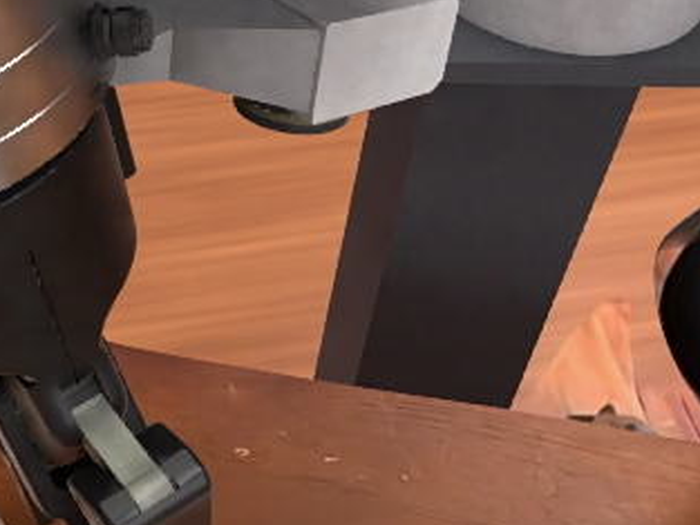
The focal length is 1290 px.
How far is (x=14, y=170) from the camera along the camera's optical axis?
24.1cm

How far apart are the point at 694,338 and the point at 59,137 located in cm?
73.3

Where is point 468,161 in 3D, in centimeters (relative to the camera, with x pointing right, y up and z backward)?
(6.5, 5.5, -74.9)

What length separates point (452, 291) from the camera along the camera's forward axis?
0.826 meters

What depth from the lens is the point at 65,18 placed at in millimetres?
240

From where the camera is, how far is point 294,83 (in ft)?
0.881

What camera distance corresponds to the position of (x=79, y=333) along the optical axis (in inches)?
11.23

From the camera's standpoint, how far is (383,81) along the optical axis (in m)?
0.279

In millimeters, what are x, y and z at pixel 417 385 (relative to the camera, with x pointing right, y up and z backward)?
(45, -84, -891)

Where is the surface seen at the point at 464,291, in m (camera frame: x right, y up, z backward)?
(0.070, -0.019, -0.827)

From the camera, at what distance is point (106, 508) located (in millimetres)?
282

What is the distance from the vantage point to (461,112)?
0.722 meters

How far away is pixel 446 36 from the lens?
0.285 meters
